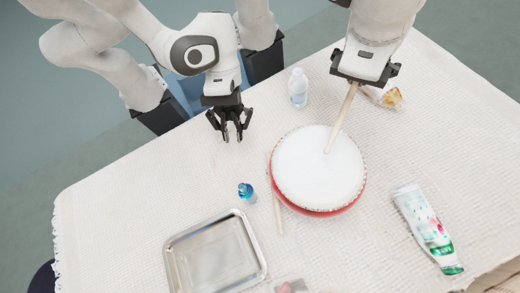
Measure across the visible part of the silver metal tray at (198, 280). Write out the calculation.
Real size ≈ 26.0 cm
Edge pixels: (167, 281), (256, 240)
Apparent size = √((256 − 167)² + (281 − 240)²) = 98 px
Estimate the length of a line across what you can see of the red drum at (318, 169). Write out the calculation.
Real size ≈ 23.2 cm
Edge pixels: (284, 204), (351, 137)
Apparent size = √((351 − 284)² + (204 − 137)²) = 95 px
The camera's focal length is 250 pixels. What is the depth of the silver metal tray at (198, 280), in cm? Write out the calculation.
Distance = focal length × real size ÷ apparent size = 250 × 26.0 ÷ 98 = 66.3 cm
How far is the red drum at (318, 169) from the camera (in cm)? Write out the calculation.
Distance = focal length × real size ÷ apparent size = 250 × 23.2 ÷ 95 = 61.1 cm
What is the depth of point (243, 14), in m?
0.84
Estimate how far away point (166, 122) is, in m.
1.06
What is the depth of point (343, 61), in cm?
40.2
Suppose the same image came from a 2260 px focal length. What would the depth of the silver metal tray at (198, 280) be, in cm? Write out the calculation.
Distance = focal length × real size ÷ apparent size = 2260 × 26.0 ÷ 98 = 599.6 cm
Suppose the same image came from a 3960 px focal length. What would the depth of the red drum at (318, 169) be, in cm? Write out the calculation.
Distance = focal length × real size ÷ apparent size = 3960 × 23.2 ÷ 95 = 967.1 cm
